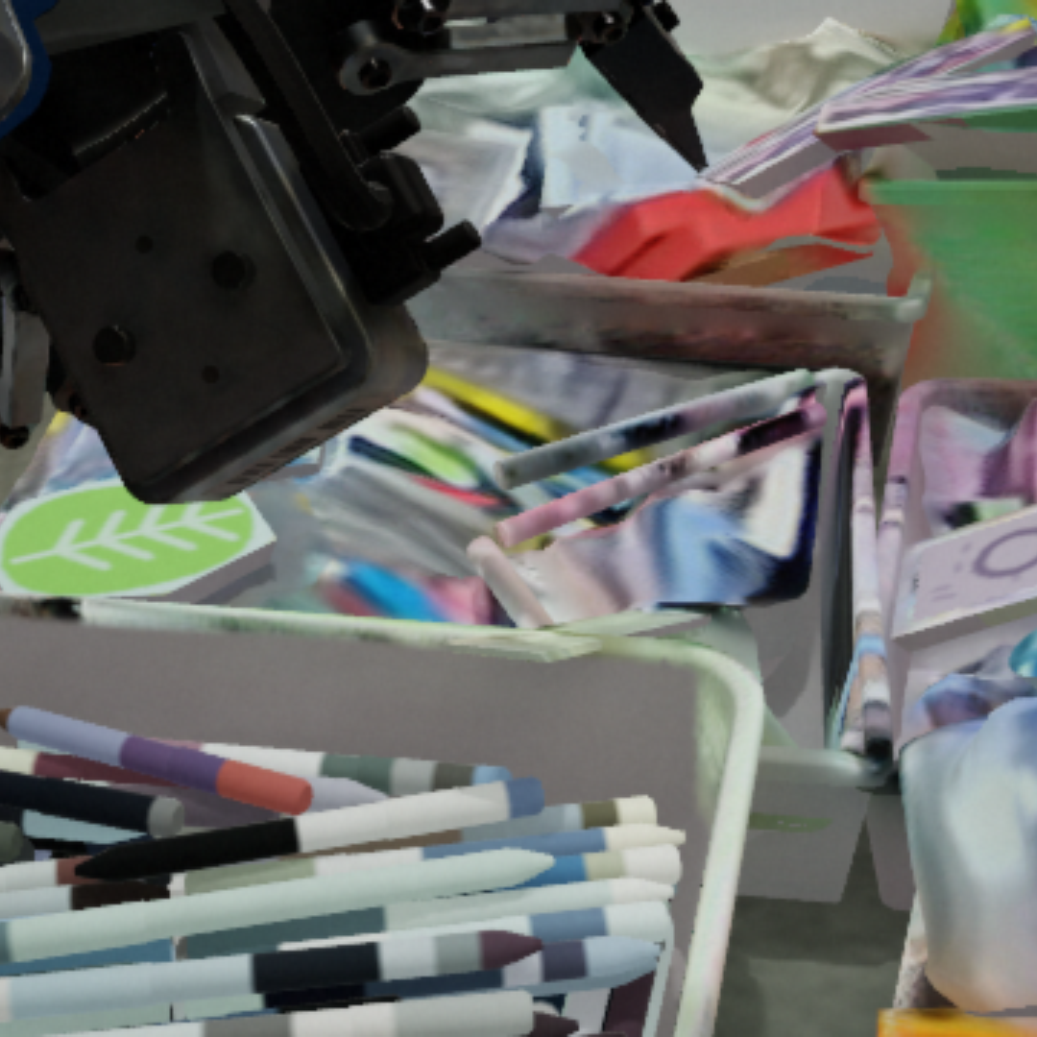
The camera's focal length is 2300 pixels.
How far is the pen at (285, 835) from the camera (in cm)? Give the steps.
Real size ~ 11.8 cm
Endpoints: (75, 871), (544, 793)
Size in the image = sqrt((544 - 75)**2 + (871 - 793)**2) = 475 px
Depth = focal length * real size / size in the image = 2300 * 11.8 / 475 = 57.1 cm
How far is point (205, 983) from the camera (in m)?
0.531
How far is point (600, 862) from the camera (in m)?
0.577
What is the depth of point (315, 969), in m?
0.533
